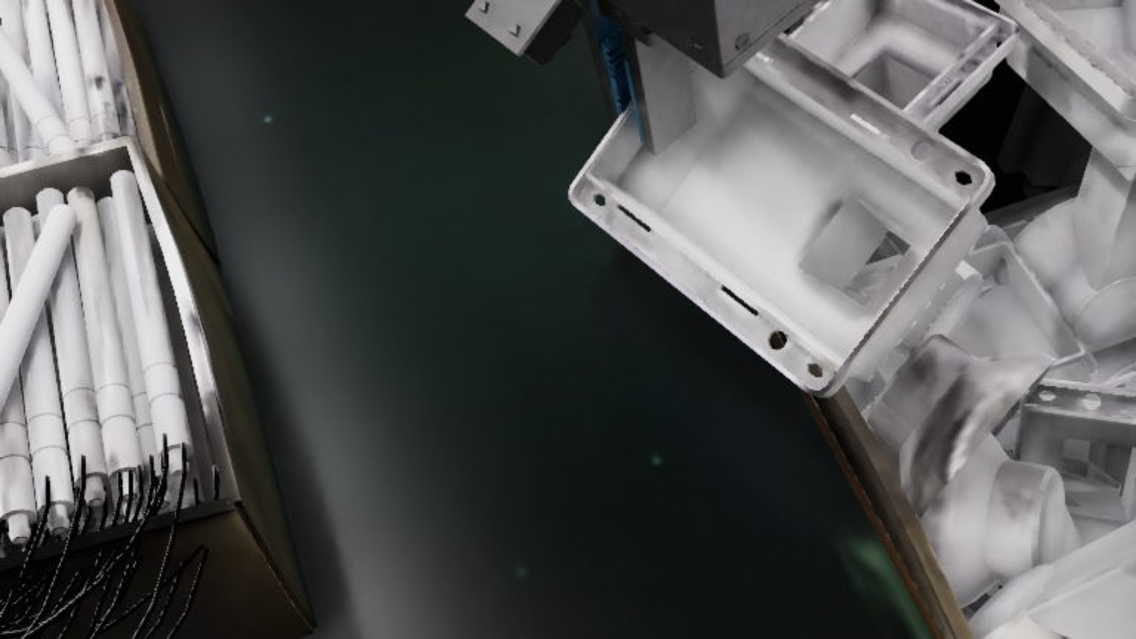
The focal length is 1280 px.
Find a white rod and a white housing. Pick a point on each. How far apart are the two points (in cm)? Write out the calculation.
White rod: at (55, 145), depth ≈ 55.1 cm
White housing: at (799, 178), depth ≈ 49.3 cm
Difference in the image plane ≈ 31.1 cm
Depth difference = 55.1 - 49.3 = 5.8 cm
Straight-line distance = √(difference in the image plane² + depth difference²) = √(31.1² + 5.8²) = 31.6 cm
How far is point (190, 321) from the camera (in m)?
0.44
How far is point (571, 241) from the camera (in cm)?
59.5
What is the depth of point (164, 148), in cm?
58.6
